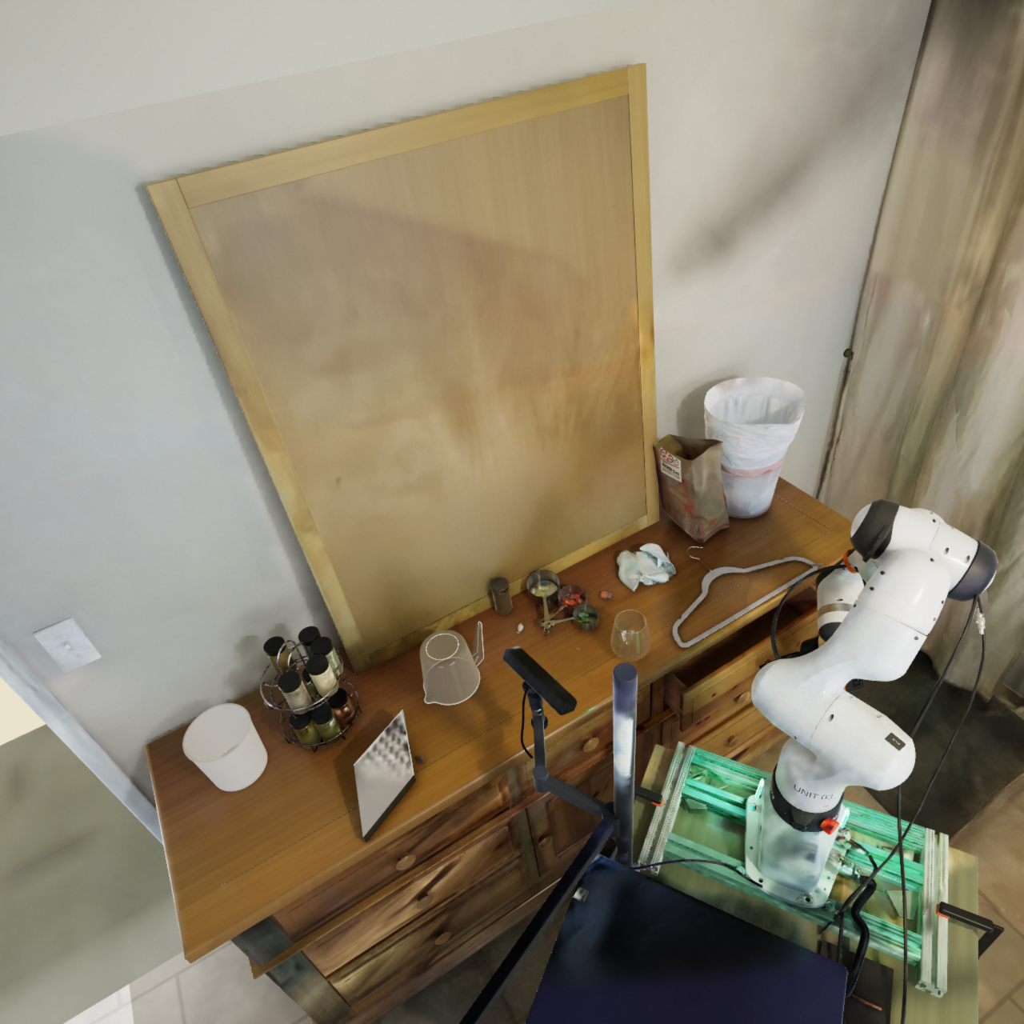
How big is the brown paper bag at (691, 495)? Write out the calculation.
True size ≈ 27.2 cm
Edges: (687, 437), (694, 539)
Size in pixels = √((694 − 687)² + (539 − 437)²) = 102 px
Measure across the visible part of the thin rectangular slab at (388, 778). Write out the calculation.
True size ≈ 11.7 cm
Edges: (360, 756), (406, 793)
Size in pixels = √((406 − 360)² + (793 − 756)²) = 59 px
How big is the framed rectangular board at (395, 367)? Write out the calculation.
True size ≈ 89.9 cm
Edges: (250, 430), (651, 257)
Size in pixels = √((651 − 250)² + (430 − 257)²) = 437 px
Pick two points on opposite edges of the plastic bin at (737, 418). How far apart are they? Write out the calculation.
True size ≈ 37.1 cm
Edges: (754, 377), (754, 516)
Size in pixels = 516 − 377 = 139 px
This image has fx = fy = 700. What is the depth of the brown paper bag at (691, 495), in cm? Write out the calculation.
Depth = focal length × true size ÷ size in pixels = 700 × 27.2 ÷ 102 = 186.7 cm
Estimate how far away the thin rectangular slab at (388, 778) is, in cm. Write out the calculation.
Depth = focal length × true size ÷ size in pixels = 700 × 11.7 ÷ 59 = 138.8 cm
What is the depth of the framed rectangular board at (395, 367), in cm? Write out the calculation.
Depth = focal length × true size ÷ size in pixels = 700 × 89.9 ÷ 437 = 144.0 cm
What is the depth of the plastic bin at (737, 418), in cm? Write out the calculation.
Depth = focal length × true size ÷ size in pixels = 700 × 37.1 ÷ 139 = 186.8 cm
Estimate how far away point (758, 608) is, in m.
1.663
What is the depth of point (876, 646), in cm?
105.4
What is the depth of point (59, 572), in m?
1.276
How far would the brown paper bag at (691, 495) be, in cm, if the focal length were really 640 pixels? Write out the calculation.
Depth = focal length × true size ÷ size in pixels = 640 × 27.2 ÷ 102 = 170.7 cm
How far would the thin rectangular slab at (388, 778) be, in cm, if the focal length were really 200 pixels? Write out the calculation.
Depth = focal length × true size ÷ size in pixels = 200 × 11.7 ÷ 59 = 39.7 cm
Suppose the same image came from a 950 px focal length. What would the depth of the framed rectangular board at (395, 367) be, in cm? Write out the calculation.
Depth = focal length × true size ÷ size in pixels = 950 × 89.9 ÷ 437 = 195.4 cm
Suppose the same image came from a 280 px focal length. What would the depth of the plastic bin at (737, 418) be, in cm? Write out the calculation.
Depth = focal length × true size ÷ size in pixels = 280 × 37.1 ÷ 139 = 74.7 cm
